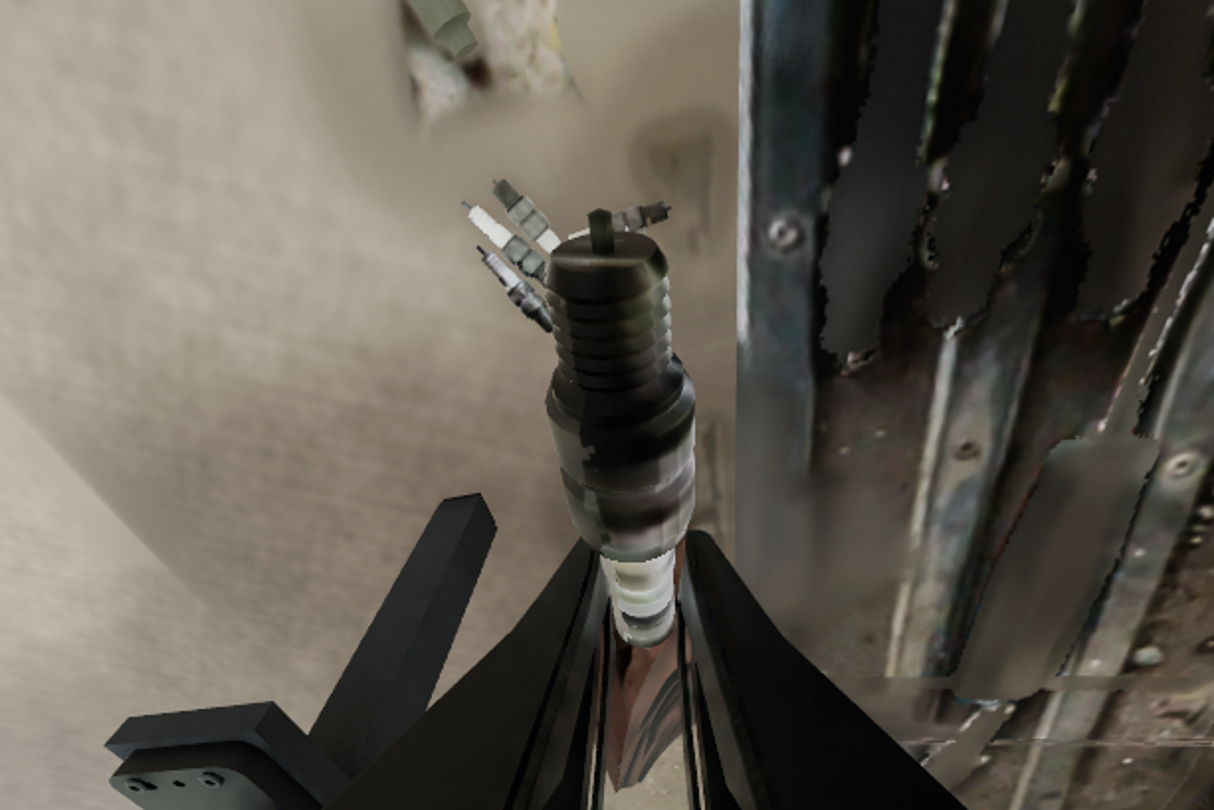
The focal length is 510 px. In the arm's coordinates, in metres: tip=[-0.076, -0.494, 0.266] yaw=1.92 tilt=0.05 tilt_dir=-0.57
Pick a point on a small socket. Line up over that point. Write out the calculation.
Small socket: at (446, 20)
Spot straight below the gripper: (655, 234)
Error right in the image ~ -0.115 m
Error up in the image ~ 0.122 m
Image right, in the arm's axes = (cos(yaw), sin(yaw)) = (cos(1.92), sin(1.92)) = (-0.342, 0.940)
Image up, in the arm's axes = (-sin(yaw), cos(yaw)) = (-0.940, -0.342)
Move = error right * image right + error up * image up = -0.115 * (-0.342, 0.940) + 0.122 * (-0.940, -0.342) = (-0.075, -0.150) m
New position = tip + move = (-0.076, -0.494) + (-0.075, -0.150) = (-0.151, -0.644) m
Distance to move = sqrt((-0.075)**2 + (-0.150)**2) = 0.168 m
Already lined up (within 0.02 m)? 0.168 >= 0.02, so no
